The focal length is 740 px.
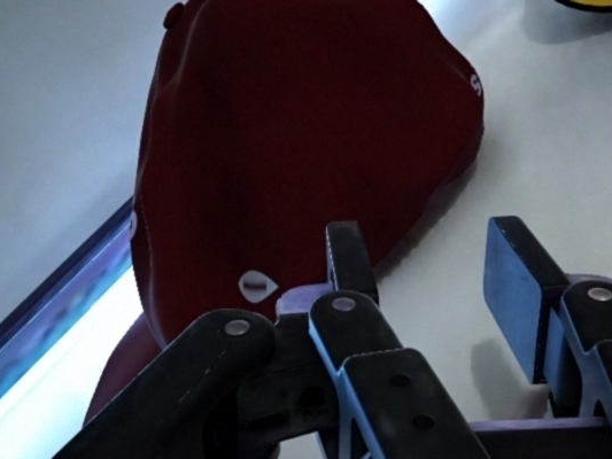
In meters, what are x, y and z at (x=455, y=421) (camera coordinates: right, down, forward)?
(0.018, 0.023, 0.090)

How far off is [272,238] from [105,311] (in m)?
0.32

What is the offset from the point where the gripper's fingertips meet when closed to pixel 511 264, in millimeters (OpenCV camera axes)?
(15, 0, -21)

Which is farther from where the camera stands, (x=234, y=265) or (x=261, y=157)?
(x=234, y=265)

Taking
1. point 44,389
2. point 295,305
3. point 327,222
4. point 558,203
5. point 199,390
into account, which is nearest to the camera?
point 199,390

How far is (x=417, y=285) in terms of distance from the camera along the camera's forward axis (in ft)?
0.93

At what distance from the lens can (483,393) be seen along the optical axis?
0.691ft

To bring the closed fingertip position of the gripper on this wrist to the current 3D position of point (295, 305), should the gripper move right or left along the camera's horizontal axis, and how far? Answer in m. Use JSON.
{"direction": "left", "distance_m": 0.029}

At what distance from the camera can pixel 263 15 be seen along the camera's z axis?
0.977 feet

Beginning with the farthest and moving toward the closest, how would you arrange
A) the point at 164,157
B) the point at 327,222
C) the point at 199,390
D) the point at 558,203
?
the point at 164,157
the point at 327,222
the point at 558,203
the point at 199,390

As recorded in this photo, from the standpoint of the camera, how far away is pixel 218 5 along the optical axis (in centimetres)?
30.7

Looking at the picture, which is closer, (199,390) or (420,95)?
(199,390)

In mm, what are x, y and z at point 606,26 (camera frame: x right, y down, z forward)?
(142, -96, 349)

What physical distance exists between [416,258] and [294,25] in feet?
0.35

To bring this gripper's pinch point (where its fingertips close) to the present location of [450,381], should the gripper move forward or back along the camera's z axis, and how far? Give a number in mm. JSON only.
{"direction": "forward", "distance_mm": 51}

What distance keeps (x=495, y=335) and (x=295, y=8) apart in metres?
0.16

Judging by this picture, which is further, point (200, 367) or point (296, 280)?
point (296, 280)

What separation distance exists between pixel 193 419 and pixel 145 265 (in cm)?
26.8

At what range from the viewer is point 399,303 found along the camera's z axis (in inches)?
11.09

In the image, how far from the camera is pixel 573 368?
130mm

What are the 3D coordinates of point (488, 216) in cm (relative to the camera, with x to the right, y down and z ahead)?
(7.1, -0.5, 28.7)

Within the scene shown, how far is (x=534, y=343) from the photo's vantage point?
141 millimetres

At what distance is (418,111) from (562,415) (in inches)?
6.89

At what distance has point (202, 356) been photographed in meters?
0.11

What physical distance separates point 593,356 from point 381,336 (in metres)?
0.03

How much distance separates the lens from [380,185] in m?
0.28

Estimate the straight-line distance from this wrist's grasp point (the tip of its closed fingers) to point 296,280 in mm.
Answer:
120
